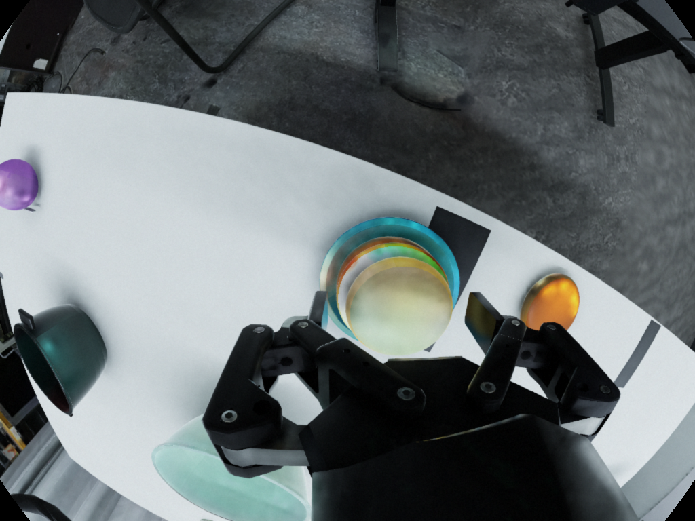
**Question:** How far back from the purple fruit at (x=35, y=189) is the black chair at (x=155, y=14) along the optical axis? Say it as you would aloud.
**Answer:** Twenty-one centimetres

**Question:** For pixel (x=359, y=185) and pixel (x=425, y=311), which is farther from the camera?
**Answer:** Pixel (x=359, y=185)

**Question:** How far does the dark green pot at (x=60, y=342) lie from the point of view of this shot? Say it as you would aloud.
**Answer:** Seventeen centimetres

**Question:** From the purple fruit at (x=35, y=189), how far is the dark green pot at (x=60, y=342)? Say it as you would aloud.
**Answer:** Eighteen centimetres

